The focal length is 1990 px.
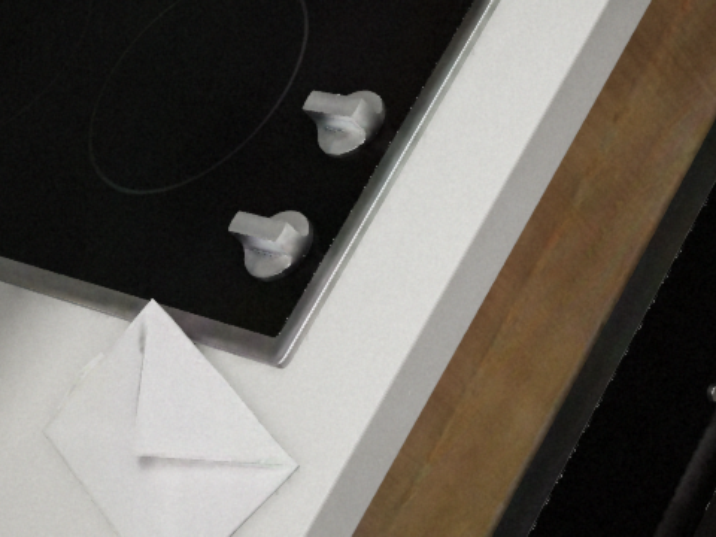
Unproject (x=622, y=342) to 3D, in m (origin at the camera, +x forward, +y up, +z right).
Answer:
(1.053, -0.039, 0.140)

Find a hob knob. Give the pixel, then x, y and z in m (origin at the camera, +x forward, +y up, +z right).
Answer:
[258,239], at (1.005, 0.015, -0.050)

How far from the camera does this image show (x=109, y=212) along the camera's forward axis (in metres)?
1.12

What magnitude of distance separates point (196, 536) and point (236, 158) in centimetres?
23.2

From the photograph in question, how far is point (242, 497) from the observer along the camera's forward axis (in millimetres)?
945

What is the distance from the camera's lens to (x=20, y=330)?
3.688 ft

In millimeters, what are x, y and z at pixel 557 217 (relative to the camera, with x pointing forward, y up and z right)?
(1026, 27, 103)

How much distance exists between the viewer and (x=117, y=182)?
1.14 m

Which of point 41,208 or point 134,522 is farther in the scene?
point 41,208

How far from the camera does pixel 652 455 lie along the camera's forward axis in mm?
1078

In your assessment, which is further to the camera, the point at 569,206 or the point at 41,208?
the point at 41,208

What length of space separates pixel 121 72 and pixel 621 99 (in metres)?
0.32

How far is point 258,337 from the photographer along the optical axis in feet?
3.27

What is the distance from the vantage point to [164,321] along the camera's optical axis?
1039 millimetres

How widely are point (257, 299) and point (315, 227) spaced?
4.7cm

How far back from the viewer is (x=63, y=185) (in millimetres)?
1166

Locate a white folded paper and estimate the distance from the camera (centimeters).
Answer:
(166,425), 99.3 centimeters

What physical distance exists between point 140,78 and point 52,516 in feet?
0.95

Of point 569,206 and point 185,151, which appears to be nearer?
point 569,206
